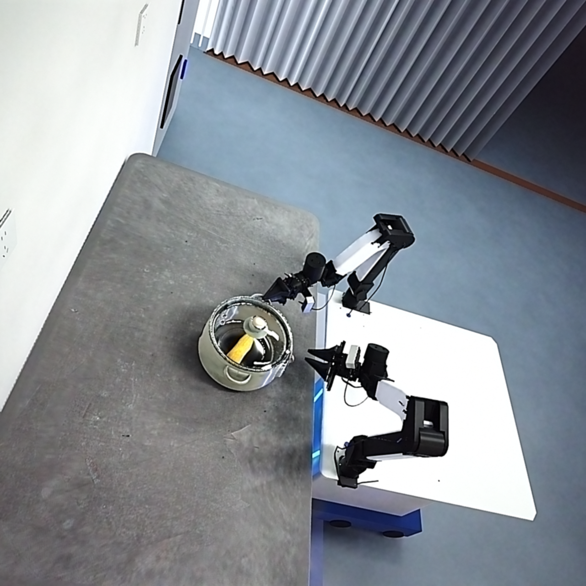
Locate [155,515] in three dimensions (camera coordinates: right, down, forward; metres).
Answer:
(-0.310, 0.502, 1.055)

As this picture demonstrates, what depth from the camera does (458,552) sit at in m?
2.106

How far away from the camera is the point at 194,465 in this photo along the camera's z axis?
45.35 inches

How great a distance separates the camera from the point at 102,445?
3.607 ft

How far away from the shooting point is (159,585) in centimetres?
98.3

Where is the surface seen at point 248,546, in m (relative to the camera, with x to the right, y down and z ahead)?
(-0.103, 0.591, 1.091)

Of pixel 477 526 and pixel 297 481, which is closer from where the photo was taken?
pixel 297 481

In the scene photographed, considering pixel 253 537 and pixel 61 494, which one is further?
pixel 253 537

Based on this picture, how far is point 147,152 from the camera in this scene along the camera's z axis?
228.5 cm

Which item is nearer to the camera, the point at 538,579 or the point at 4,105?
the point at 4,105

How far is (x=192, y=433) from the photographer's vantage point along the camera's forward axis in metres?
1.195

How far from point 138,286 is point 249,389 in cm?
45.6

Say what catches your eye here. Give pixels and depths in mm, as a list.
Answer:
- clear lid (257, 326): 1232 mm
- grey-green pot (247, 383): 1256 mm

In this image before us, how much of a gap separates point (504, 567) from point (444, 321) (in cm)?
138.0

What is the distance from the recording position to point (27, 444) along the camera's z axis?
1042 millimetres

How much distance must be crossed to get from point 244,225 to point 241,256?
154 millimetres

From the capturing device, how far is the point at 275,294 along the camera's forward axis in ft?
4.550

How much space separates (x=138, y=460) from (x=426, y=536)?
154.4cm
